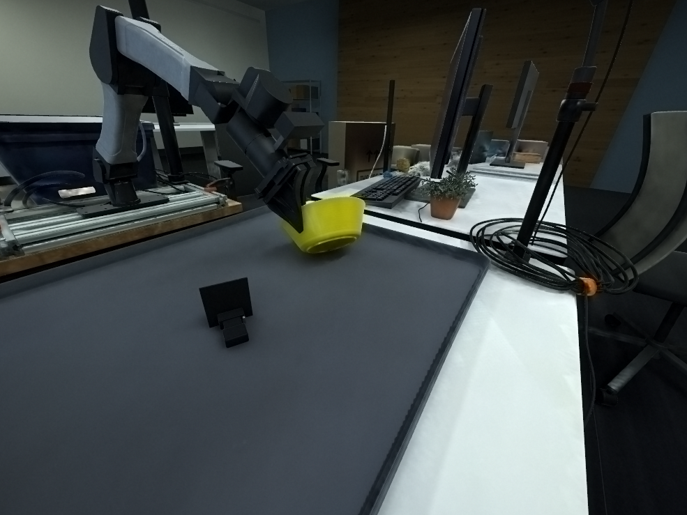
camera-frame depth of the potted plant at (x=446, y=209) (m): 0.759
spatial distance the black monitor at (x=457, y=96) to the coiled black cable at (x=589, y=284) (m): 0.483
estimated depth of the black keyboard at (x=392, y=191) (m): 0.942
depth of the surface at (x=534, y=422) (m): 0.277
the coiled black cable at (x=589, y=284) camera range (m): 0.467
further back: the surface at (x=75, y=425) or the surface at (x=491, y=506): surface at (x=75, y=425)
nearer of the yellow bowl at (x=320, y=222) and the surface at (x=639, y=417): yellow bowl at (x=320, y=222)
